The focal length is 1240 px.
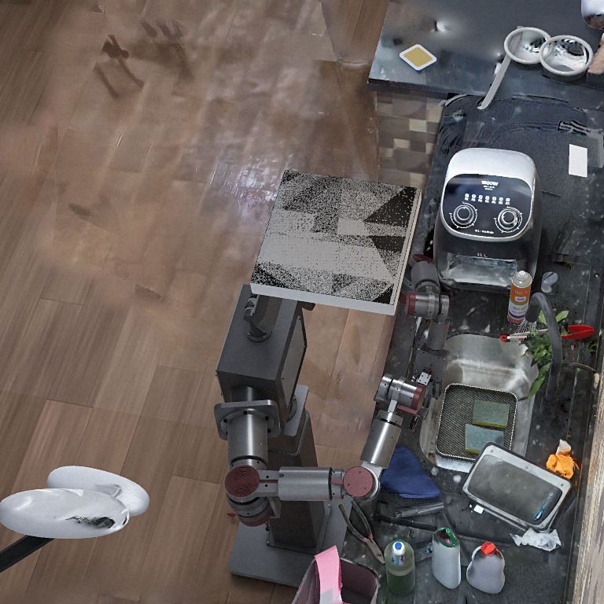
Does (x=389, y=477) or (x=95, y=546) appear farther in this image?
(x=95, y=546)

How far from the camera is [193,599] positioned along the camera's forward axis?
4313 mm

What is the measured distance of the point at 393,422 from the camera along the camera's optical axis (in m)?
3.072

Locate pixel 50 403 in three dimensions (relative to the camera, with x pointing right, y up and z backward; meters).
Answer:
(-0.967, -0.392, -4.784)

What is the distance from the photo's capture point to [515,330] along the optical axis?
3.739m

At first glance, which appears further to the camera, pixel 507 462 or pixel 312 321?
pixel 312 321

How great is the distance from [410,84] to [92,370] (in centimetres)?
166.4

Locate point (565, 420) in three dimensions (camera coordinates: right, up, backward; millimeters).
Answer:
(754, -339, -3565)

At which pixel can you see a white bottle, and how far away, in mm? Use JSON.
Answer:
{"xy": [447, 544], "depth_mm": 3089}

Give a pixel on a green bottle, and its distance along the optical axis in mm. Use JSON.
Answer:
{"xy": [401, 583], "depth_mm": 3206}

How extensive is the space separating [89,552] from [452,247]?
1.796 m

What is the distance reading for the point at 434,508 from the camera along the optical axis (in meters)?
3.414

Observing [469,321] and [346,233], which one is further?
[469,321]

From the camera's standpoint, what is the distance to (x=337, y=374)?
4751 mm

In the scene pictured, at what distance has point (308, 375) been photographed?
15.616 ft

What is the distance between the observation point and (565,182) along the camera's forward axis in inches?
157.43

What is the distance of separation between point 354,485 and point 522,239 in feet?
3.250

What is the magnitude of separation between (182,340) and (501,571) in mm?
2063

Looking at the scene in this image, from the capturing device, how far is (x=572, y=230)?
12.775 ft

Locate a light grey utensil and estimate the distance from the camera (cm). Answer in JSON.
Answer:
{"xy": [495, 86], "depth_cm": 421.3}
